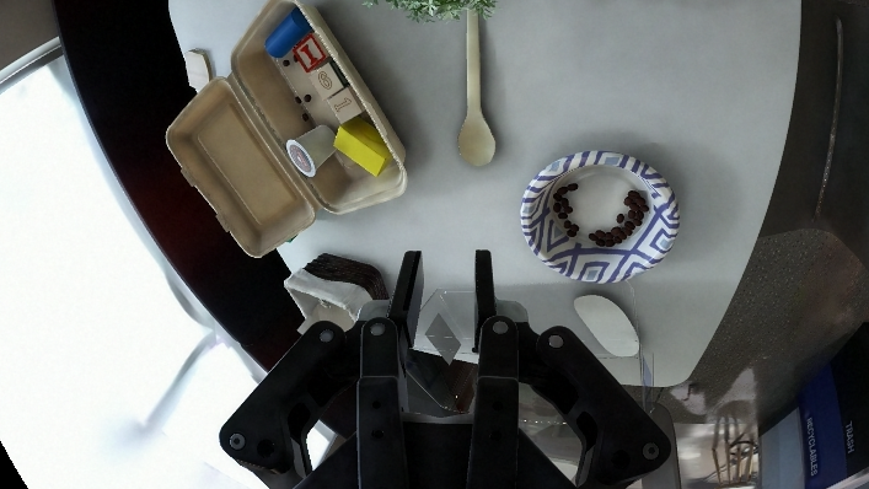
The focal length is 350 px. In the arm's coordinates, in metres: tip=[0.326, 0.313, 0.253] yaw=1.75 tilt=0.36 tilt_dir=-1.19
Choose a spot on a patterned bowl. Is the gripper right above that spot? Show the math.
Patterned bowl: pixel (586, 171)
Going straight down, the gripper lands at: (528, 106)
Gap right in the picture ≈ 0.062 m
Gap up in the picture ≈ -0.053 m
Picture right, in the arm's axes = (cos(yaw), sin(yaw)) = (cos(1.75), sin(1.75)) = (-0.178, 0.984)
Picture up, in the arm's axes = (-sin(yaw), cos(yaw)) = (-0.984, -0.178)
Move = gap right × picture right + gap up × picture up = 0.062 × (-0.178, 0.984) + (-0.053) × (-0.984, -0.178) = (0.041, 0.070) m
Goal = tip + move = (0.326, 0.313) + (0.041, 0.070) = (0.367, 0.383) m
Distance to move = √(0.041² + 0.070²) = 0.081 m
Lined up (within 0.02 m)? 0.081 ≥ 0.02, so no
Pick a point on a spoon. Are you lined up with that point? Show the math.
Spoon: pixel (476, 148)
Going straight down, the gripper lands at: (528, 106)
Gap right in the picture ≈ -0.047 m
Gap up in the picture ≈ -0.050 m
Picture right, in the arm's axes = (cos(yaw), sin(yaw)) = (cos(1.75), sin(1.75)) = (-0.178, 0.984)
Picture up, in the arm's axes = (-sin(yaw), cos(yaw)) = (-0.984, -0.178)
Move = gap right × picture right + gap up × picture up = -0.047 × (-0.178, 0.984) + (-0.050) × (-0.984, -0.178) = (0.058, -0.037) m
Goal = tip + move = (0.326, 0.313) + (0.058, -0.037) = (0.384, 0.276) m
Distance to move = √(0.058² + (-0.037)²) = 0.069 m
Lined up (within 0.02 m)? 0.069 ≥ 0.02, so no
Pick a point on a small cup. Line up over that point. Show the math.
Small cup: pixel (301, 155)
Going straight down, the gripper lands at: (528, 106)
Gap right in the picture ≈ -0.230 m
Gap up in the picture ≈ -0.063 m
Picture right, in the arm's axes = (cos(yaw), sin(yaw)) = (cos(1.75), sin(1.75)) = (-0.178, 0.984)
Picture up, in the arm's axes = (-sin(yaw), cos(yaw)) = (-0.984, -0.178)
Move = gap right × picture right + gap up × picture up = -0.230 × (-0.178, 0.984) + (-0.063) × (-0.984, -0.178) = (0.103, -0.215) m
Goal = tip + move = (0.326, 0.313) + (0.103, -0.215) = (0.429, 0.098) m
Distance to move = √(0.103² + (-0.215)²) = 0.238 m
Lined up before moving (within 0.02 m)? 0.238 ≥ 0.02, so no
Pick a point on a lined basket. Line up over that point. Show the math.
Lined basket: pixel (332, 285)
Going straight down, the gripper lands at: (528, 106)
Gap right in the picture ≈ -0.241 m
Gap up in the picture ≈ -0.279 m
Picture right, in the arm's axes = (cos(yaw), sin(yaw)) = (cos(1.75), sin(1.75)) = (-0.178, 0.984)
Picture up, in the arm's axes = (-sin(yaw), cos(yaw)) = (-0.984, -0.178)
Move = gap right × picture right + gap up × picture up = -0.241 × (-0.178, 0.984) + (-0.279) × (-0.984, -0.178) = (0.317, -0.187) m
Goal = tip + move = (0.326, 0.313) + (0.317, -0.187) = (0.643, 0.126) m
Distance to move = √(0.317² + (-0.187)²) = 0.368 m
Lined up before moving (within 0.02 m)? 0.368 ≥ 0.02, so no
